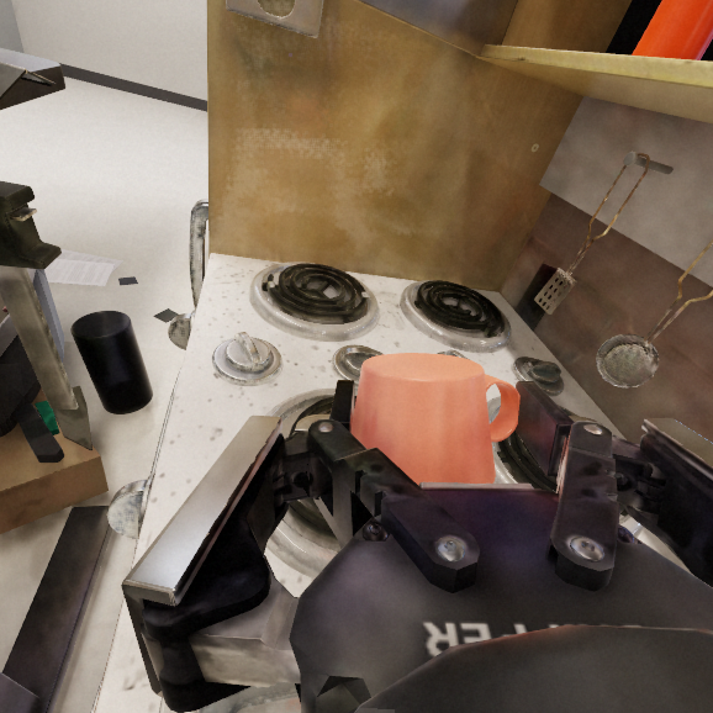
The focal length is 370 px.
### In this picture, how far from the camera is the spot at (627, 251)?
0.348 m.

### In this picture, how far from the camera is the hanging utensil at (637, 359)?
0.282 m.

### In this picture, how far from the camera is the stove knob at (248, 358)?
0.285 m.

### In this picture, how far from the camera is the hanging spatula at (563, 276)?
0.349 m.

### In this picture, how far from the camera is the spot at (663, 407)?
0.311 m.

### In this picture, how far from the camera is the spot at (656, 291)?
0.320 m.

